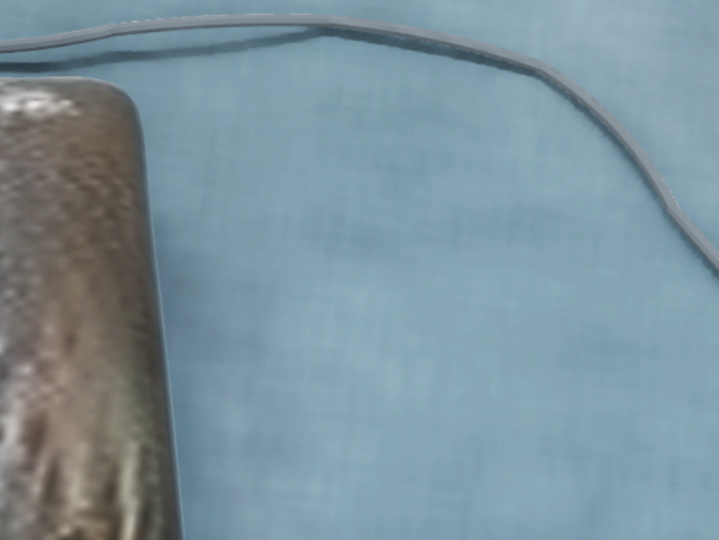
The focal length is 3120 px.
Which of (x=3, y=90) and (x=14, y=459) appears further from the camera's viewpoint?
(x=3, y=90)

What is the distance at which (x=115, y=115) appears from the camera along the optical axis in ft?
1.458

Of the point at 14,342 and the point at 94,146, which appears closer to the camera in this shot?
the point at 14,342

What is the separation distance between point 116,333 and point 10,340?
0.044ft

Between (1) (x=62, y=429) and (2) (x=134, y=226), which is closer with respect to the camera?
(1) (x=62, y=429)

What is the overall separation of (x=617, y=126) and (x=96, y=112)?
0.090 m

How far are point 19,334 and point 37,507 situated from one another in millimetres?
30

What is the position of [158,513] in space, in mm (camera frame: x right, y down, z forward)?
(-25, 30, 381)

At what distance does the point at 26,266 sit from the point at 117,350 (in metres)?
0.020

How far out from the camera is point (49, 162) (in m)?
0.430

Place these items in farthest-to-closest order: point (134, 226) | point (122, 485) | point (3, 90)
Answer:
point (3, 90)
point (134, 226)
point (122, 485)

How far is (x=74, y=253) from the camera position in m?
0.412

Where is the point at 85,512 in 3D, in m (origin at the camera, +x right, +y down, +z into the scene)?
(-0.033, 0.029, 0.379)

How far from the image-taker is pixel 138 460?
386mm

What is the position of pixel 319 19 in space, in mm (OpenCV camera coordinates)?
(-6, -40, 500)

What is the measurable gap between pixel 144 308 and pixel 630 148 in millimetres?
109

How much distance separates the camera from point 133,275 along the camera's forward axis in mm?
411

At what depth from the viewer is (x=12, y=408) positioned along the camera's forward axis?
390 mm

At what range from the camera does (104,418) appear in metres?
0.390

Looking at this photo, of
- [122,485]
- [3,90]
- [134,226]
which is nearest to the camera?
[122,485]

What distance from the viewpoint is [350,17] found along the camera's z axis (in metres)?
0.500

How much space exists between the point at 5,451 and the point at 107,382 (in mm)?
17

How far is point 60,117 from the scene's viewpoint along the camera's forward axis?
441 mm
